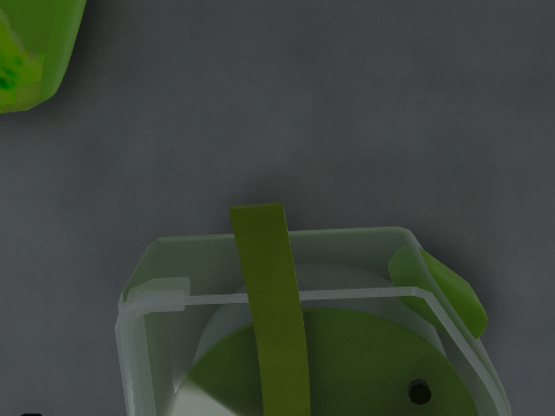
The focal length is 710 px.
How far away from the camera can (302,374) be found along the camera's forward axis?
10.5 cm

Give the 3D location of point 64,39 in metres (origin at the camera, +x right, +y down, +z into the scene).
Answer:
(-0.033, -0.026, 0.109)

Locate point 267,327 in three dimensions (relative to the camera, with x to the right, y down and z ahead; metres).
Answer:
(-0.001, 0.017, 0.102)

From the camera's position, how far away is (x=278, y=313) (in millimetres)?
101

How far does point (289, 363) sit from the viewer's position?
0.104 metres

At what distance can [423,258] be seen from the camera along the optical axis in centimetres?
11.3

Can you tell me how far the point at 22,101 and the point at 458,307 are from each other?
0.238ft

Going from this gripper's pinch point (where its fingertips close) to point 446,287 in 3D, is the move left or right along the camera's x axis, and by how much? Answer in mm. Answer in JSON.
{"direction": "right", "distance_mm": 18}

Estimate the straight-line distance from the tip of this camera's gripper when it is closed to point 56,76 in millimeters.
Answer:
71

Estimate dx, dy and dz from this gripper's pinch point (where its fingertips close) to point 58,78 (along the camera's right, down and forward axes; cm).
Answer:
(-4.3, -5.6, 0.4)

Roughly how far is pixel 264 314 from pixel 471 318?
0.032 metres

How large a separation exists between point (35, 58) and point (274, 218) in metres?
0.042

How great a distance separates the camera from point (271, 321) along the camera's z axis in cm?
10.1

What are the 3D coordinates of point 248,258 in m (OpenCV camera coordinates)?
(-0.004, 0.007, 0.097)

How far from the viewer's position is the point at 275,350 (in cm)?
10.3

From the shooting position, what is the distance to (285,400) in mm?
106

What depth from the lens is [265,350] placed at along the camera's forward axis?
4.05 inches

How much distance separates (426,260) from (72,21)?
0.066 meters

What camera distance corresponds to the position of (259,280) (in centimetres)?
9.8
